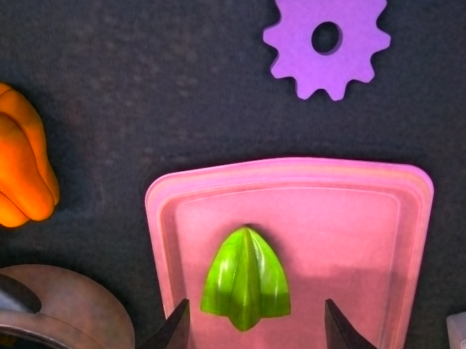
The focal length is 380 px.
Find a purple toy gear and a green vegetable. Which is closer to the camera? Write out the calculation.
Purple toy gear: at (351, 62), depth ≈ 16.4 cm
Green vegetable: at (256, 275), depth ≈ 19.3 cm
Compare the depths: 16.4 < 19.3
Answer: purple toy gear
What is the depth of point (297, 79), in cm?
16.7
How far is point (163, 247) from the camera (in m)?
0.205
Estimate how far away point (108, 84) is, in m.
0.176
